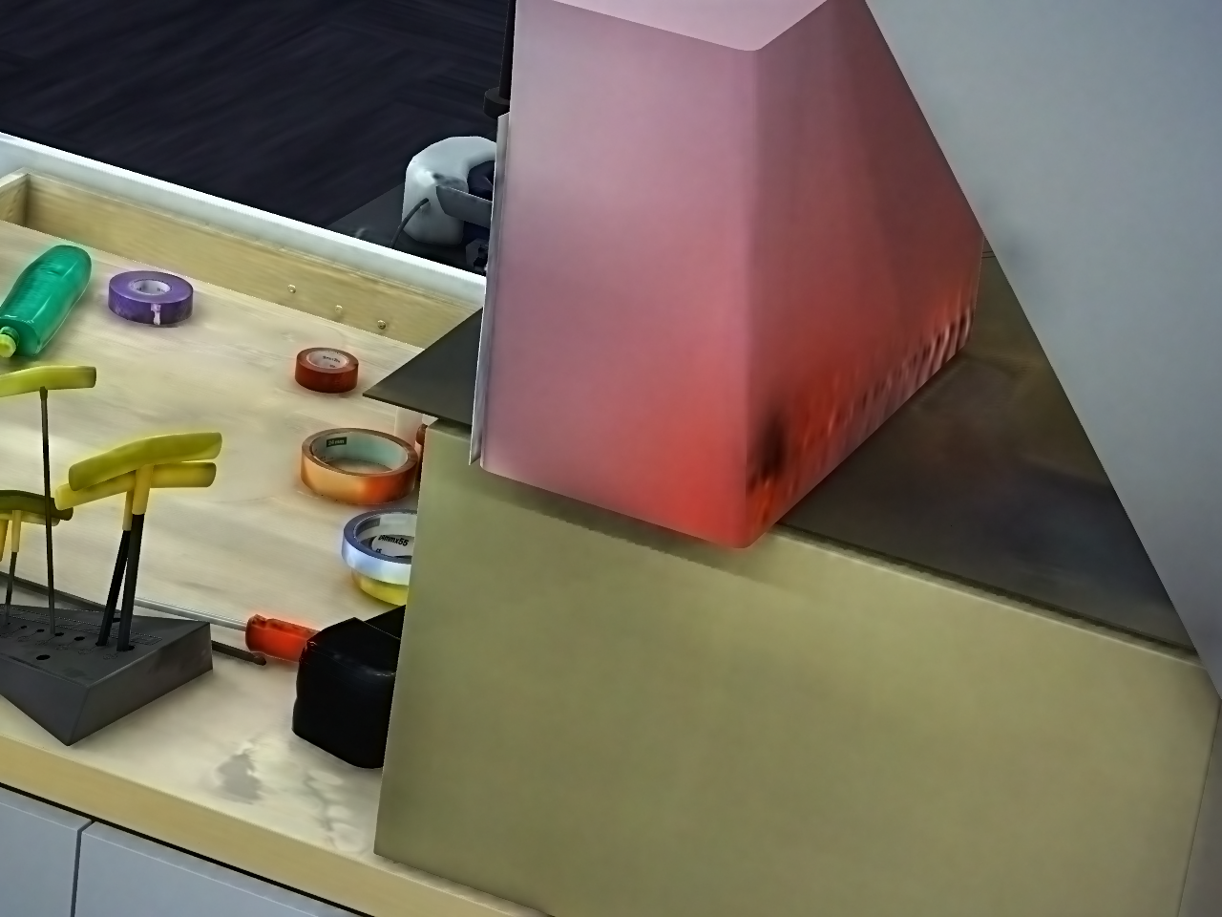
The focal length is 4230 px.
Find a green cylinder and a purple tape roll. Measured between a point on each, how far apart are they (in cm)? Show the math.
Green cylinder: pixel (31, 315), depth ≈ 349.3 cm
Purple tape roll: pixel (137, 286), depth ≈ 362.0 cm
Gap across the image ≈ 7.9 cm
Depth gap = 362.0 − 349.3 = 12.7 cm
Distance = √(gap across the image² + depth gap²) = √(7.9² + 12.7²) = 15.0 cm
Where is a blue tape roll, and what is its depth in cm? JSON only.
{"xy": [407, 525], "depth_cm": 321.3}
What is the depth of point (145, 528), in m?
3.228
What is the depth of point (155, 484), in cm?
289.8
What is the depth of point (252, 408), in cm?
345.7
